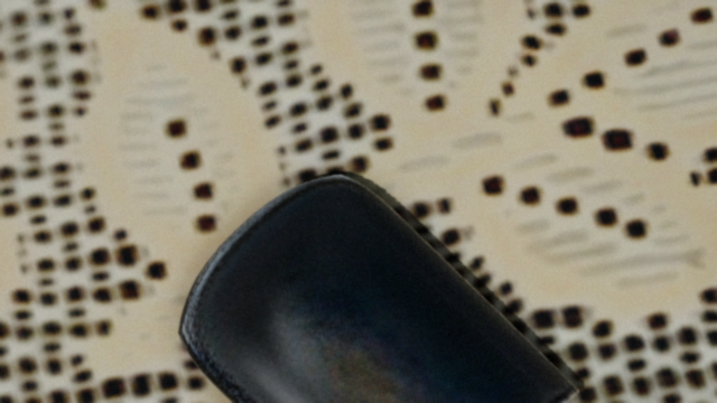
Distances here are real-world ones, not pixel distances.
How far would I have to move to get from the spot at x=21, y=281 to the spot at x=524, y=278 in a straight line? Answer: Roughly 0.109 m
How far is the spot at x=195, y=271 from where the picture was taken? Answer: Roughly 0.448 m
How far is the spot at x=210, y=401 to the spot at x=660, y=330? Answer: Roughly 0.097 m
